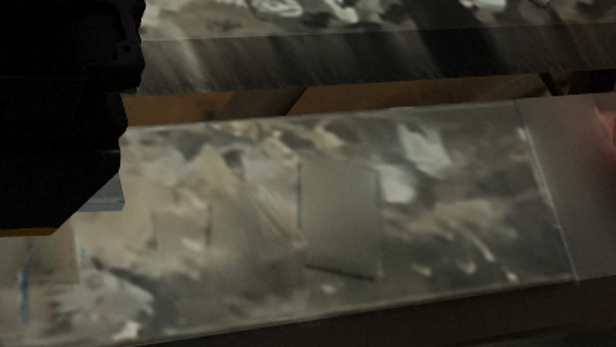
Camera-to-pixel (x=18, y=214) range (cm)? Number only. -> 41.4
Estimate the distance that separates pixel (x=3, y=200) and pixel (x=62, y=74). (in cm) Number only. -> 5.6
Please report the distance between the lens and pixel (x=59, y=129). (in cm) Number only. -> 39.4
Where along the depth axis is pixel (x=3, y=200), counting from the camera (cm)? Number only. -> 40.6
